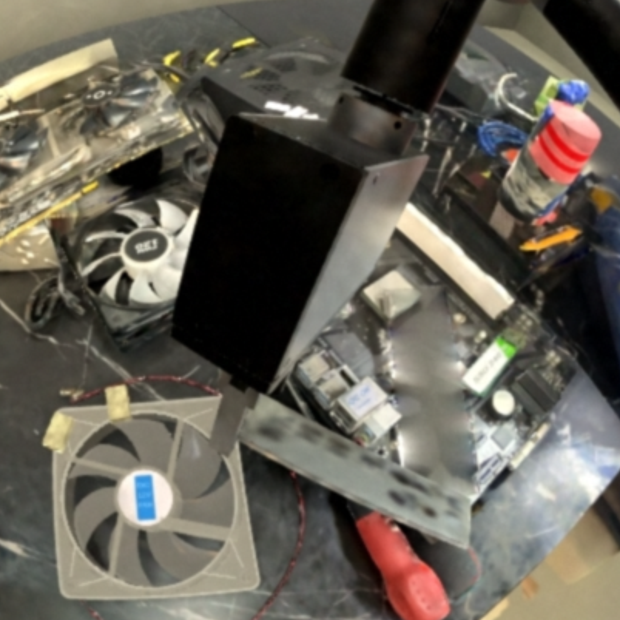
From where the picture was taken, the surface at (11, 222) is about 287 millimetres away.
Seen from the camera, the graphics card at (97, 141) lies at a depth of 303 millimetres.
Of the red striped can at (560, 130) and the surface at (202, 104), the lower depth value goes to the red striped can at (560, 130).
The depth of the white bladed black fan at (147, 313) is 298 millimetres.
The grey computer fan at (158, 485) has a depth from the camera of 234 millimetres.
